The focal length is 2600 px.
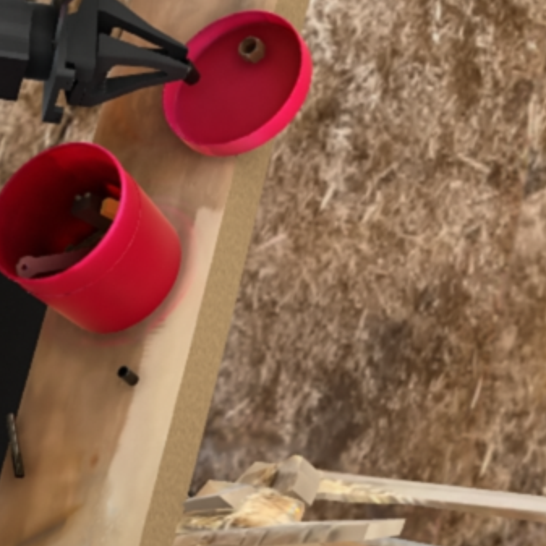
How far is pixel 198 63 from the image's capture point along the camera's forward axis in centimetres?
198.9

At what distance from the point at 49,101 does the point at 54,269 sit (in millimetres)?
125

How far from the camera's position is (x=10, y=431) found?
6.218 ft

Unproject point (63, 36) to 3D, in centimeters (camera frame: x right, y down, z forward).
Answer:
(-15.1, -17.1, 188.1)

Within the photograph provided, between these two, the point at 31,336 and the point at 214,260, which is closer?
the point at 214,260

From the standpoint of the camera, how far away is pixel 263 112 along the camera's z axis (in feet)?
6.346

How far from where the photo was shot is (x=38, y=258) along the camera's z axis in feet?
6.081

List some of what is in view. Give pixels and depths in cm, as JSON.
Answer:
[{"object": "red plastic lid", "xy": [242, 102], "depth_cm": 194.9}]

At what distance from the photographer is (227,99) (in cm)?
195.7

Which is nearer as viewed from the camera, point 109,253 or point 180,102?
point 109,253

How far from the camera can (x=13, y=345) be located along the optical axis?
8.366 ft

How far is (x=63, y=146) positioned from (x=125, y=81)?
0.083m

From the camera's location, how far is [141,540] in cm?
180.3

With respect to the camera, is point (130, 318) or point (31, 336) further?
point (31, 336)

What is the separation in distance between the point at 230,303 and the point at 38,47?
0.766 ft

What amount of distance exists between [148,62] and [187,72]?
0.116ft

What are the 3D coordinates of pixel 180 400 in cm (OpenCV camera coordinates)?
(-6.5, 9.1, 185.1)

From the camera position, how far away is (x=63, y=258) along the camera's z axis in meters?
1.868
